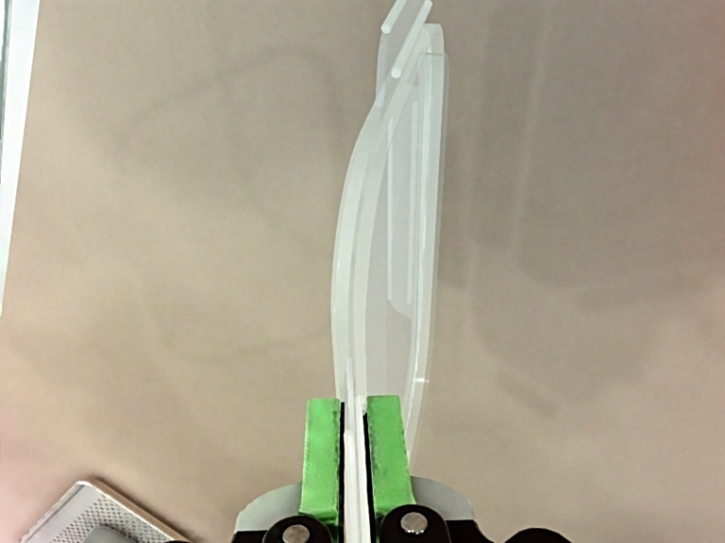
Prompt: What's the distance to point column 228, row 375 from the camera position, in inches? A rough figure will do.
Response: Close to 19 in.

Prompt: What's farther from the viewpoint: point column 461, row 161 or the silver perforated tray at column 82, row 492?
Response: The silver perforated tray at column 82, row 492, by depth.

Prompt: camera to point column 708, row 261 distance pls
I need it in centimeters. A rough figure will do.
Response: Approximately 31 cm.

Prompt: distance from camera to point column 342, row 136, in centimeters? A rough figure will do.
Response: Close to 33 cm.

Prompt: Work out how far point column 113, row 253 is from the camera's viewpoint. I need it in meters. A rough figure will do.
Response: Maybe 0.43 m.

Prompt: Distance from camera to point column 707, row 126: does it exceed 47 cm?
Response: no

